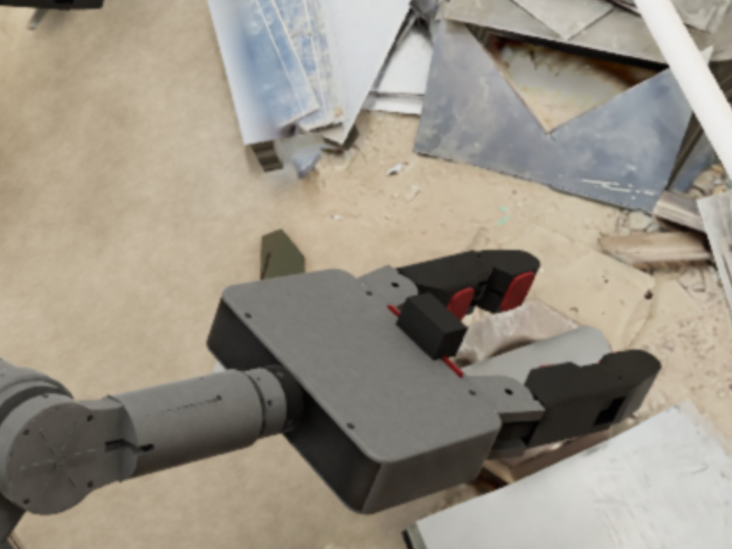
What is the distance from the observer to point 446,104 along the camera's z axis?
1.574 metres

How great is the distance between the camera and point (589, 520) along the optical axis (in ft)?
4.159

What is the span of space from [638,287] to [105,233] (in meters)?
0.678

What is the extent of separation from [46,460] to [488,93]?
971 millimetres

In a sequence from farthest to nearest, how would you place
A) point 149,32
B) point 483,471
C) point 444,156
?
point 149,32
point 444,156
point 483,471

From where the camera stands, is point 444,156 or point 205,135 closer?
point 444,156

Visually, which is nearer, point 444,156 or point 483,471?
point 483,471

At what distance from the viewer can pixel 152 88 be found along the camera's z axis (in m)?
1.773

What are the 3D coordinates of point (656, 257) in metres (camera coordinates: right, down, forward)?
(0.316, -0.018, 1.422)

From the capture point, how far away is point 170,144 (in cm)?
171.1

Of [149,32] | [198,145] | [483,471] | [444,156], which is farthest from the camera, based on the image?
[149,32]

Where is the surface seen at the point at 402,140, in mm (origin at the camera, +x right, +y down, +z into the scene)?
(46, -167, 1616)

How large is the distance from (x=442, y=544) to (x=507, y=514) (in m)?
0.070

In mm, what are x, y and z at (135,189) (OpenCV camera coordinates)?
(-302, -111, 1684)

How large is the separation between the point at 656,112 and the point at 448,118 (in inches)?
10.01

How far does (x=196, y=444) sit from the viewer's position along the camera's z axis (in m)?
0.734

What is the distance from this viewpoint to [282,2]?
5.434ft

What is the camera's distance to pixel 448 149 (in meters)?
1.579

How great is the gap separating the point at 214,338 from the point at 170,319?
72.5 centimetres

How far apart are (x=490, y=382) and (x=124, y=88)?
1.071 meters

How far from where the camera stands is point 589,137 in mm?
1495

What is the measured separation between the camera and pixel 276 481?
141.3cm
